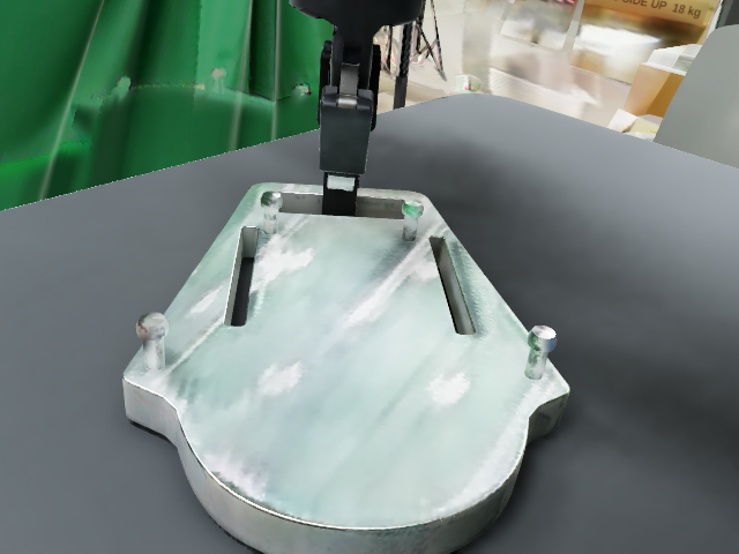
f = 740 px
[request] what depth is the pale green slab at pixel (298,406) at
(Unit: millimeters)
[reply] 295
[request] Does the gap between the lens and point (446,541) exceed 100 mm? Yes or no?
[reply] yes
[request] Estimate the real-world distance between the pale green slab at pixel (298,406) and point (398,313). (Unit: millimeters)
[reply] 85
[request] Taking point (398,313) as the closer one, how much farther is point (534,158) in millimeters?
[reply] 269
[request] Range to point (647,470) in millimeters?
[reply] 312
[request] Check: point (405,416) nearer than 710 mm to camera? Yes or no?
[reply] yes
[request] So how far away from us is point (634,249) in this picture in millimeters?
[reply] 493
[request] Give me the range from the camera to point (460,291). (Unit: millimeters)
[reply] 387
